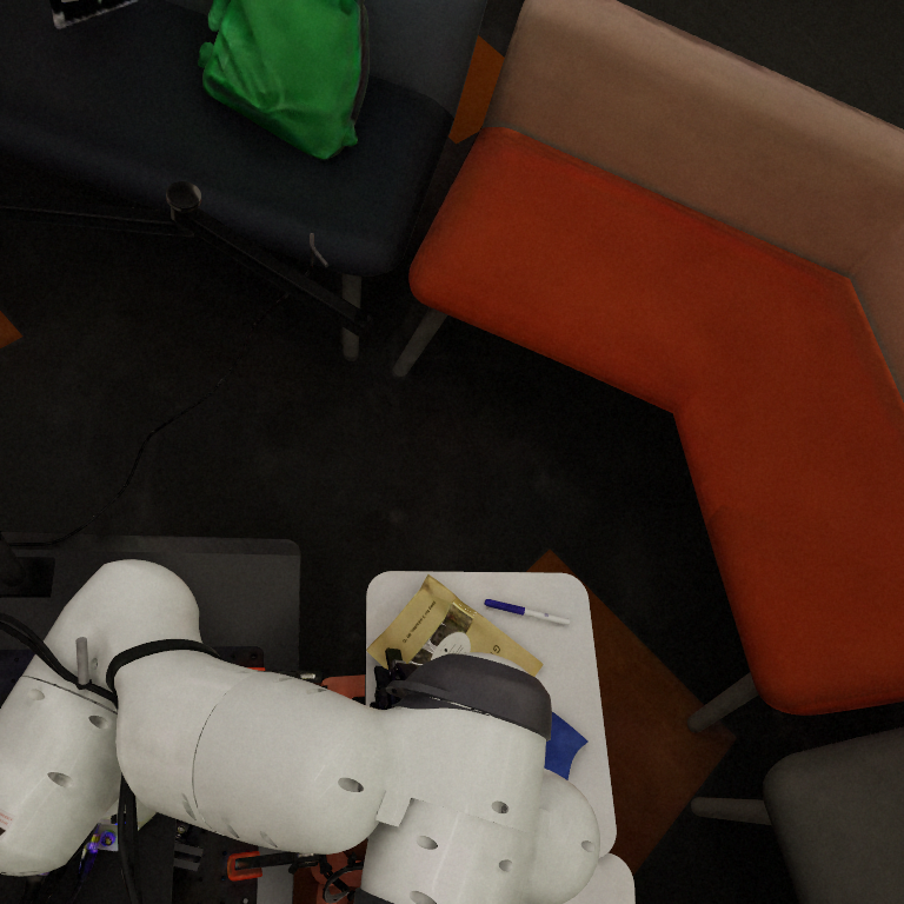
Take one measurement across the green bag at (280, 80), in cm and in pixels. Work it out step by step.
Actual span ≈ 38.0 cm
Opposite edges: (202, 80), (368, 80)
Span in the image = 368 - 202 = 166 px
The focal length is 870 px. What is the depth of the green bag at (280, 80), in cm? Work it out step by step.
Depth = focal length · actual span / span in the image = 870 · 38.0 / 166 = 199.2 cm
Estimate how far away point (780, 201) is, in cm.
203.5
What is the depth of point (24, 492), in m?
1.91
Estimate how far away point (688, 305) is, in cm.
197.6
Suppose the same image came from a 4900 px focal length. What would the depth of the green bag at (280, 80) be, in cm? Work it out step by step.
Depth = focal length · actual span / span in the image = 4900 · 38.0 / 166 = 1121.7 cm
